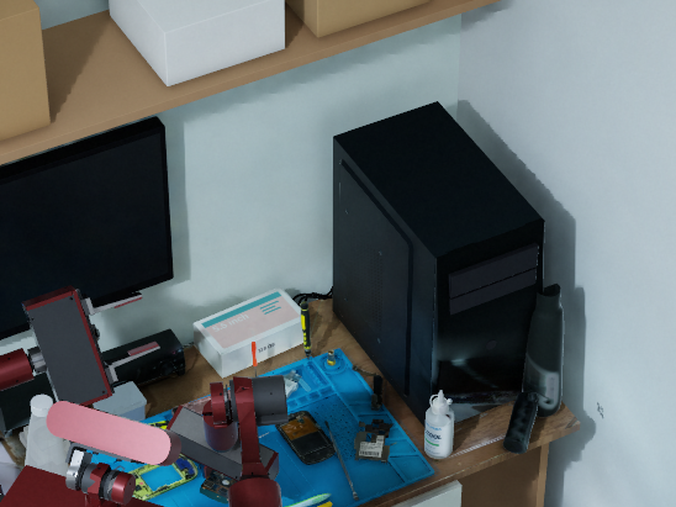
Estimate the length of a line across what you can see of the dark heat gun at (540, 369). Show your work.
Physical size ≈ 6.0 cm
Opposite edges: (524, 366), (562, 374)
Size in the image = √((562 - 524)² + (374 - 366)²) = 39 px
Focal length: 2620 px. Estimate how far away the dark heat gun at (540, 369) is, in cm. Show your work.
Distance = focal length · physical size / size in the image = 2620 · 6.0 / 39 = 403.1 cm
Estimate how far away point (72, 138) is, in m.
3.468
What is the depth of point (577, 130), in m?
3.819
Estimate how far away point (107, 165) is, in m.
3.769
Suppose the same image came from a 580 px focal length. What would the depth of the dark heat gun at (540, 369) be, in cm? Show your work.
Distance = focal length · physical size / size in the image = 580 · 6.0 / 39 = 89.2 cm
